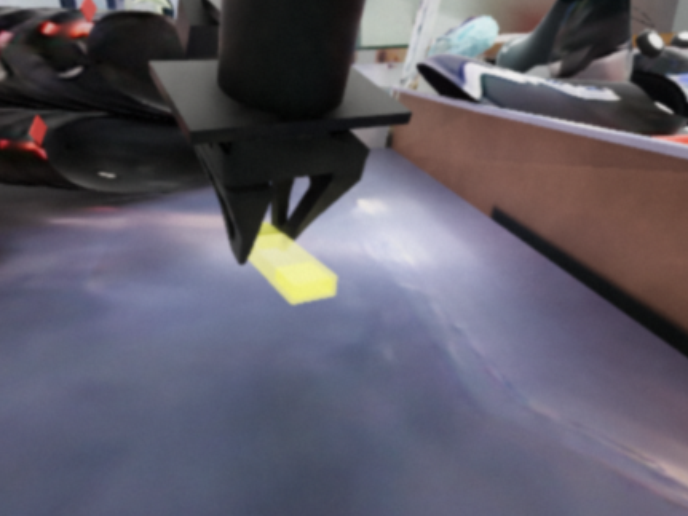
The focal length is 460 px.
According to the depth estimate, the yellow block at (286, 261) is 22.8 cm from the camera.
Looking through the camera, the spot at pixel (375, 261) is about 35.7 cm away.
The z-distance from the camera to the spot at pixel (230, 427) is 20.2 cm.
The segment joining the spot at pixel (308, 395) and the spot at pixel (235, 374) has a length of 4.1 cm.
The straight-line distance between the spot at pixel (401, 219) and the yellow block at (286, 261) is 23.0 cm.
